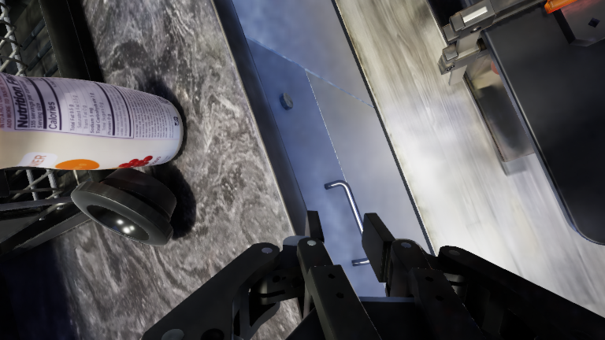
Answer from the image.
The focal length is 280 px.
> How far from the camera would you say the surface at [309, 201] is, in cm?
31.1 centimetres.
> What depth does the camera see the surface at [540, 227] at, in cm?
85.5 centimetres.
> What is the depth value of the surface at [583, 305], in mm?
824 millimetres.
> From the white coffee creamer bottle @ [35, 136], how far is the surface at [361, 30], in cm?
107.1 centimetres.
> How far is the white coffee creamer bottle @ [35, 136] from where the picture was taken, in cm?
18.2 centimetres.
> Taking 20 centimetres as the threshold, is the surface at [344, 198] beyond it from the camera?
Yes.
